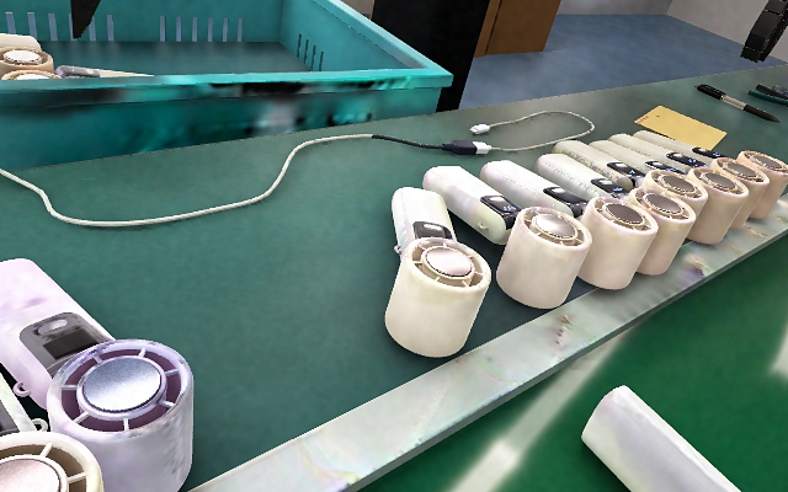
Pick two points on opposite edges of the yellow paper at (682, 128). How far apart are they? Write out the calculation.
Physical size ≈ 10.1 cm
Edges: (646, 113), (717, 143)
Size in pixels = √((717 - 646)² + (143 - 113)²) = 77 px
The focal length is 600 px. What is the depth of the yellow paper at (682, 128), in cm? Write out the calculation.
Depth = focal length · physical size / size in pixels = 600 · 10.1 / 77 = 78.7 cm
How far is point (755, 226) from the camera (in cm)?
63.4
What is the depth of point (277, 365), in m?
0.345
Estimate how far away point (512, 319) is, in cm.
42.4
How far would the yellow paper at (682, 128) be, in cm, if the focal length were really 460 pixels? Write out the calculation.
Depth = focal length · physical size / size in pixels = 460 · 10.1 / 77 = 60.3 cm
